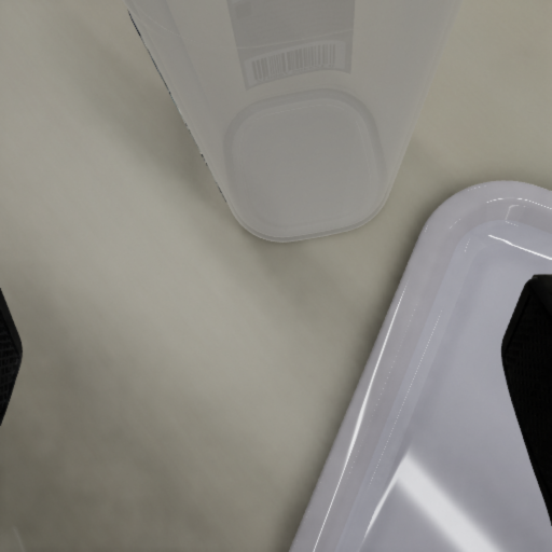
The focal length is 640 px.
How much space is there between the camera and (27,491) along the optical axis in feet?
0.717

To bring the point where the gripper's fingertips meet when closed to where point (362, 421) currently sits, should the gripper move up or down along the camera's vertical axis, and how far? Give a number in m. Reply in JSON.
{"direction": "down", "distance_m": 0.040}

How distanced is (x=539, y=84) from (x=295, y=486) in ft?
0.568

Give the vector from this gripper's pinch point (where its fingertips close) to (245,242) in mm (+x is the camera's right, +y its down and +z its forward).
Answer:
(-8, -19, 110)

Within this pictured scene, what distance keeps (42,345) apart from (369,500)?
0.126m

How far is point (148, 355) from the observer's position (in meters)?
0.227

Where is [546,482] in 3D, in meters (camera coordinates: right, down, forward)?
(0.048, 0.037, 0.113)

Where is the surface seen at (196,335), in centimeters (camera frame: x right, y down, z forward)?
(-2.8, 2.1, 22.8)

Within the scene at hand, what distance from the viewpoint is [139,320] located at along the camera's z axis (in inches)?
9.08

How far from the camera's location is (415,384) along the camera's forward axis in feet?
0.705

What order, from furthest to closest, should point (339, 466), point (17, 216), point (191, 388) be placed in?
point (17, 216)
point (191, 388)
point (339, 466)

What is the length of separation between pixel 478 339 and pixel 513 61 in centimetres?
11.0

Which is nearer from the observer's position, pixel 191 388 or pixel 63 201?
pixel 191 388

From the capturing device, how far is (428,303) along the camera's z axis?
216 mm

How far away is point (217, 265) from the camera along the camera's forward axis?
0.234 meters

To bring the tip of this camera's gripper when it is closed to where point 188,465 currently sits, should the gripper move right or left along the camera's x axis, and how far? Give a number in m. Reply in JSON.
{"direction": "left", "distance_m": 0.026}

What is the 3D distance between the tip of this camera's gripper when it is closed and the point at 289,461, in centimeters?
10.6

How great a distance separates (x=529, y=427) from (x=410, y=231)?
0.122 meters

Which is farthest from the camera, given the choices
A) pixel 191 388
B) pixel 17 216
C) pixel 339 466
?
pixel 17 216

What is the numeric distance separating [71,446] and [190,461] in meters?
0.042

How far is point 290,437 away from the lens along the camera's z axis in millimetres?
217

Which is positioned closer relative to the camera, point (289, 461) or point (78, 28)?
point (289, 461)

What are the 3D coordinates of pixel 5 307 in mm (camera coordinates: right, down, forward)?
(-52, 6, 124)

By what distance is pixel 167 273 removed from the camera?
23.4 cm

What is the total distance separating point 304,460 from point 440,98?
5.64 inches

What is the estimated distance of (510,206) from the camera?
0.724 feet

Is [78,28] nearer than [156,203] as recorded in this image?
No
